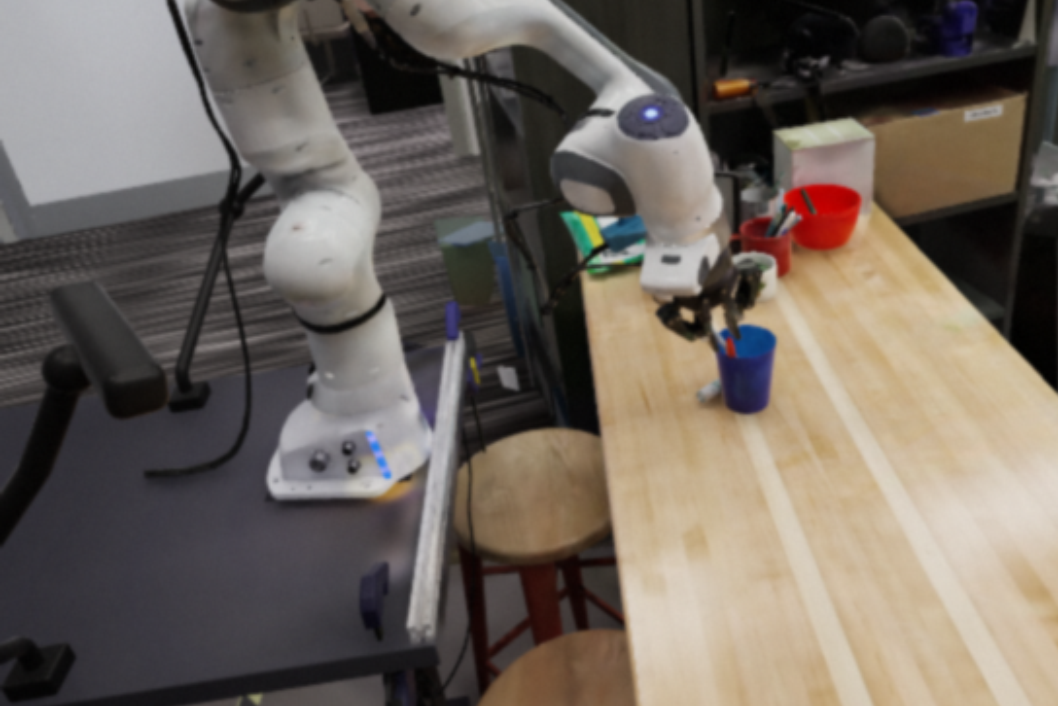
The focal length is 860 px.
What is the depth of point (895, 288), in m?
1.388
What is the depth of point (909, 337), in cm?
126.0
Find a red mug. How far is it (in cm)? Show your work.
Position in the image: (775, 247)
Edges: (745, 223), (791, 257)
Size in pixels = √((791 - 745)² + (257 - 223)²) = 57 px
Actual size ≈ 10.0 cm
Depth = focal length · actual size / size in pixels = 860 · 10.0 / 57 = 150.9 cm
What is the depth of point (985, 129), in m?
2.171
